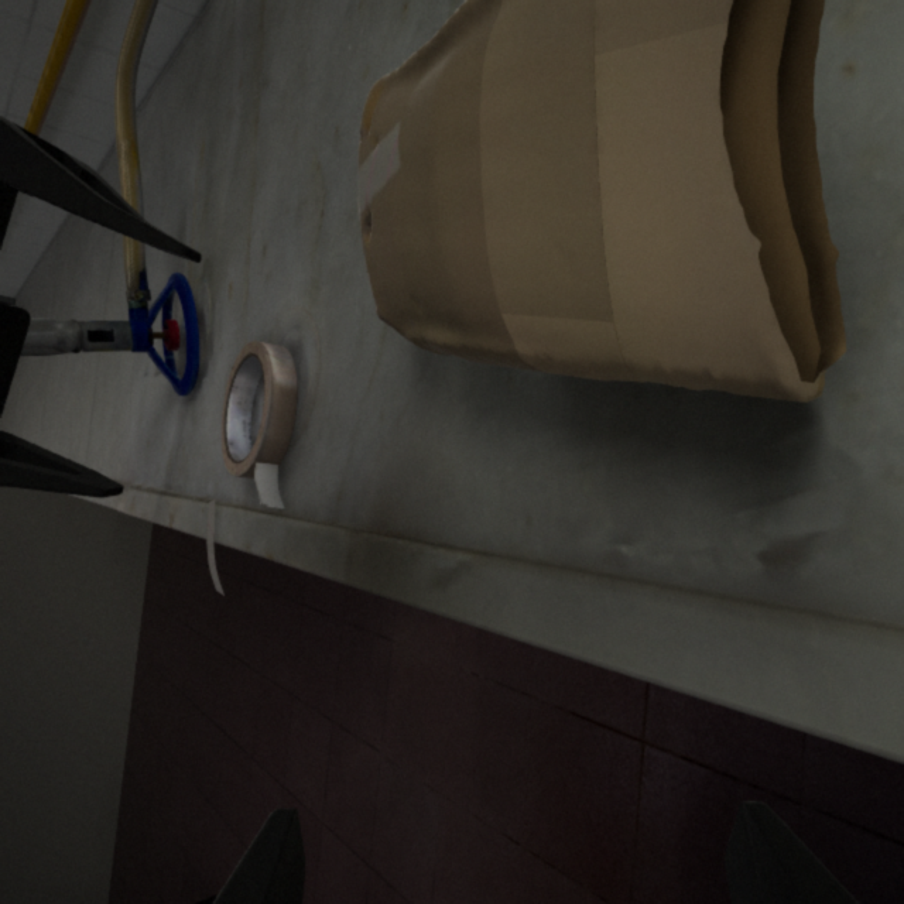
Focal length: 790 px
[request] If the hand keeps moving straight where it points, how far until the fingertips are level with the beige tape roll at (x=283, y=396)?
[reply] 40.5 cm
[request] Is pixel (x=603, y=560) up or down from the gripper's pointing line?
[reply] down
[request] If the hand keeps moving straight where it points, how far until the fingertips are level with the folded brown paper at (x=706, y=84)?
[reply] 12.3 cm
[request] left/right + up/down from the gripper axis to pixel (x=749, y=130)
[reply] right 6.0 cm and up 7.3 cm
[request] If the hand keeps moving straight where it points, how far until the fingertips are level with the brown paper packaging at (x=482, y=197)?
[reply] 17.8 cm
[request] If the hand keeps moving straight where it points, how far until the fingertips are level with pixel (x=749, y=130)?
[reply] 12.7 cm
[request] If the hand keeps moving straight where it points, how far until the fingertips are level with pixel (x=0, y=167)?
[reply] 20.8 cm
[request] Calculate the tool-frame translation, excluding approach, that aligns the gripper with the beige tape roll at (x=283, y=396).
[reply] left 12.1 cm and down 13.3 cm
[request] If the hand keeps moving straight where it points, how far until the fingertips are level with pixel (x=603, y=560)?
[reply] 15.8 cm
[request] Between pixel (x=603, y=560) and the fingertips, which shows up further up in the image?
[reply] pixel (x=603, y=560)
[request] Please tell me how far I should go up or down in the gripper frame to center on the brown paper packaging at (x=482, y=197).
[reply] up 4.7 cm
